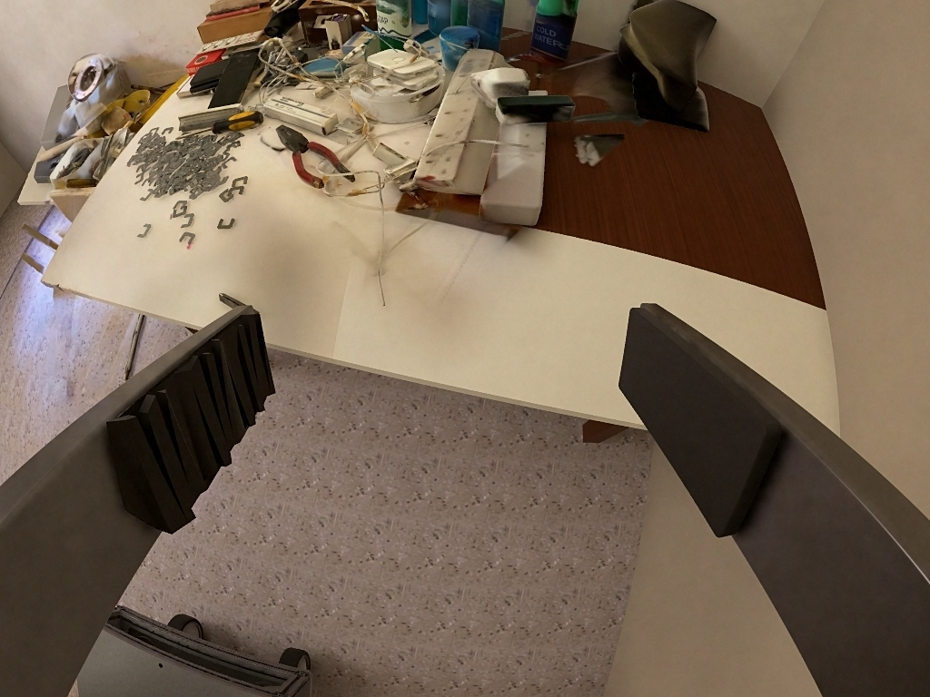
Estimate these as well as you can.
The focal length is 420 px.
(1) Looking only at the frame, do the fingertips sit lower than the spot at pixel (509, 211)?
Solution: Yes
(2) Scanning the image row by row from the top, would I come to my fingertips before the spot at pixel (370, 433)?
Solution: Yes
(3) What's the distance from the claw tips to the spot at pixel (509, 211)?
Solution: Approx. 44.5 cm
